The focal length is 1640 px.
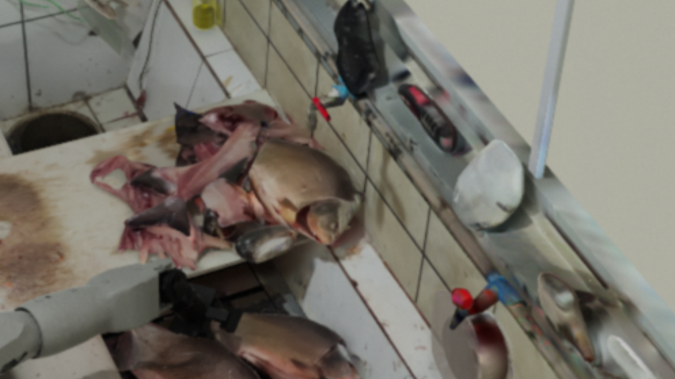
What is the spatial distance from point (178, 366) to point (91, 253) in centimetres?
30.8

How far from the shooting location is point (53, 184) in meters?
3.502

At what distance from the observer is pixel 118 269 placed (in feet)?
9.861

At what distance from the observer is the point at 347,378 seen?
325.1 centimetres

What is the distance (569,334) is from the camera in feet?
8.387

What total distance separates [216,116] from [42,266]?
1.841ft

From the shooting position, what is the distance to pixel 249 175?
3.440 metres

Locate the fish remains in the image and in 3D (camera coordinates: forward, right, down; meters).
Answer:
(242,136), at (3.564, -0.207, -0.115)

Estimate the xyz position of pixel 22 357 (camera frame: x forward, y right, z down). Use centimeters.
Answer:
(281.0, -54.1, 28.9)

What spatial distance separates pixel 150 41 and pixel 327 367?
3.749 feet

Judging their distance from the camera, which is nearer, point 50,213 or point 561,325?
point 561,325

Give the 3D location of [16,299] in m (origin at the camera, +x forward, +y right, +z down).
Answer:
(3.243, -0.636, 0.218)

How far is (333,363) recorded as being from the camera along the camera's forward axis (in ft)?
10.715

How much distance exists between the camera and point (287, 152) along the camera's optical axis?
3468mm

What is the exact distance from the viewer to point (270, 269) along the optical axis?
3.501m

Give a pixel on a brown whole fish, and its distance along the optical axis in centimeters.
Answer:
(317, 175), 340.3 centimeters

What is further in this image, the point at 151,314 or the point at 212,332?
the point at 212,332

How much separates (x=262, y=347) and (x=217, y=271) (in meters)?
0.286

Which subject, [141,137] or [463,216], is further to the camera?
[141,137]
